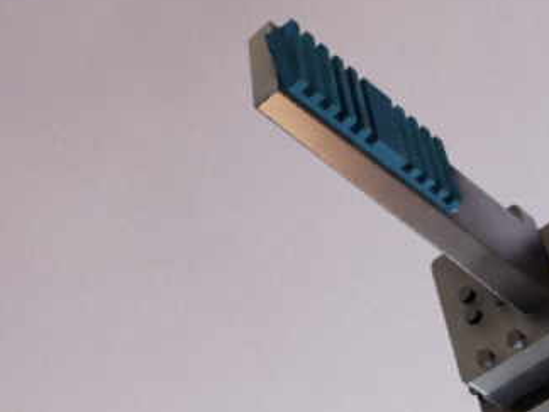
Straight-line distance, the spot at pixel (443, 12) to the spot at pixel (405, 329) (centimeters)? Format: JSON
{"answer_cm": 28}

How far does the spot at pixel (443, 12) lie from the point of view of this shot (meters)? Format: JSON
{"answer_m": 0.84}

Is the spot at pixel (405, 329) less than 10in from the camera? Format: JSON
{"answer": false}

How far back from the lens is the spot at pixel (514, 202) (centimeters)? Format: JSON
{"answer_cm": 86}

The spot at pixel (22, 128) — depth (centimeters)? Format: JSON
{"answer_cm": 84}

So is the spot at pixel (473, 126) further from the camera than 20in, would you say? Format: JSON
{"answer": true}

